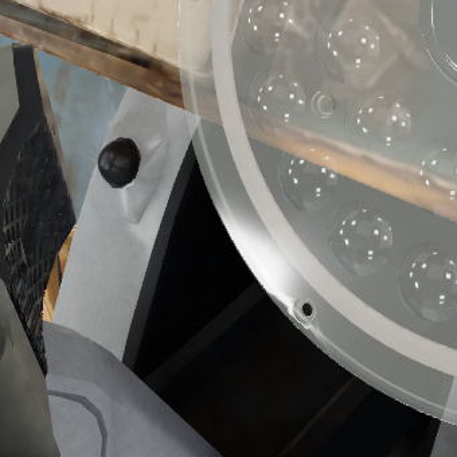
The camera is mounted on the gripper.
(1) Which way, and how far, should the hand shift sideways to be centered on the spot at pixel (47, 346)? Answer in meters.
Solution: 0.111 left
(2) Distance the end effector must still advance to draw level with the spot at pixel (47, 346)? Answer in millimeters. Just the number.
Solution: 118
